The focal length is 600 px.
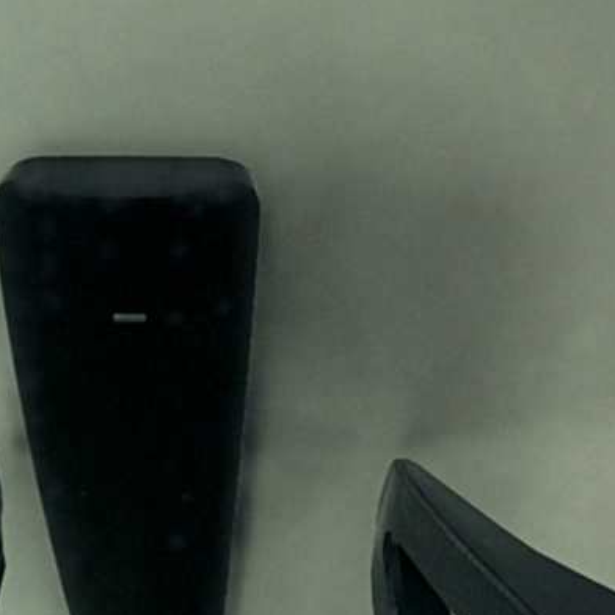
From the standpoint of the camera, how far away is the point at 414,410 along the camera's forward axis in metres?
0.110

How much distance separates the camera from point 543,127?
0.086 metres

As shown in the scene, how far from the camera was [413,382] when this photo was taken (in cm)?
10.6

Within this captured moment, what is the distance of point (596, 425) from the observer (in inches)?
4.90

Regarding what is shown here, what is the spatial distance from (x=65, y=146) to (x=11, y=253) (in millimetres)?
17

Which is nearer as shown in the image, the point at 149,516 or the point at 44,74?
the point at 44,74

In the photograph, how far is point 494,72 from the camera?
0.262 ft

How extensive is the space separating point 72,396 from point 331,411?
1.81 inches

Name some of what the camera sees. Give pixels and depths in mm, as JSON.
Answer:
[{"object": "black remote control", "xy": [116, 449], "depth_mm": 86}]

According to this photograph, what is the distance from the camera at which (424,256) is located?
0.093m

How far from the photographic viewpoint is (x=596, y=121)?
8.7cm

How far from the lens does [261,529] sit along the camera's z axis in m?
0.121

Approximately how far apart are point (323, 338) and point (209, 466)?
0.027 metres

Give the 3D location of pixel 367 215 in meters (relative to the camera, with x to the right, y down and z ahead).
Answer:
(0.009, -0.013, 0.088)

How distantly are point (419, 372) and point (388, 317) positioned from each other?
1.4cm

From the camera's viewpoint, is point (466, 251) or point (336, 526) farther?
point (336, 526)

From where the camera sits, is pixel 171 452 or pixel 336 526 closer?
pixel 171 452

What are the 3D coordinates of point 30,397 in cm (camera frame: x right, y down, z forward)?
(-4.0, 1.4, 8.2)
